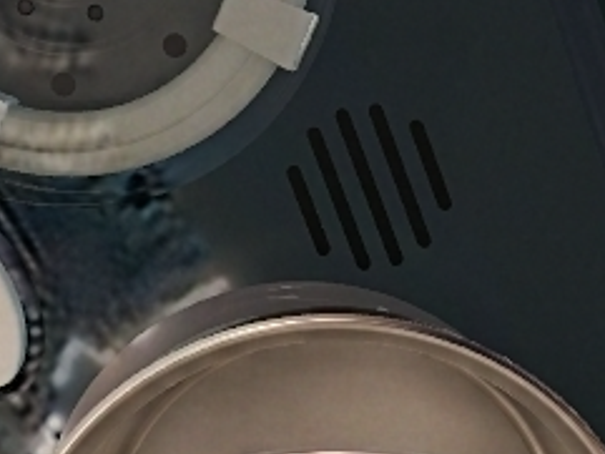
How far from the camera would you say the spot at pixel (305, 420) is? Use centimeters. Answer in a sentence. Seen from the camera, the spot at pixel (305, 420) lies at a depth of 20.1 centimetres.
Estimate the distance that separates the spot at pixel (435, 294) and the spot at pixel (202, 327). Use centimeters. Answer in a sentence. The Euclidean distance from the spot at pixel (435, 294) to the spot at pixel (202, 327) measures 4.1 centimetres.
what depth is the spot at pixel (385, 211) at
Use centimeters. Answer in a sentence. From the lens, the spot at pixel (385, 211) is about 20.8 centimetres away.
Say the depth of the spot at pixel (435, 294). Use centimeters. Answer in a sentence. The camera is separated from the spot at pixel (435, 294) by 21.0 centimetres.
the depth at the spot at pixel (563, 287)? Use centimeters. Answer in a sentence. The camera sees the spot at pixel (563, 287) at a depth of 20.9 centimetres.
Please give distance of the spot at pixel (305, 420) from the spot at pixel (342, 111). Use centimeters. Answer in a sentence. As the crow flies, the spot at pixel (305, 420) to the spot at pixel (342, 111) is 5.2 centimetres.
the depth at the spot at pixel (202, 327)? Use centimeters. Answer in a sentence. The camera is separated from the spot at pixel (202, 327) by 21.1 centimetres.
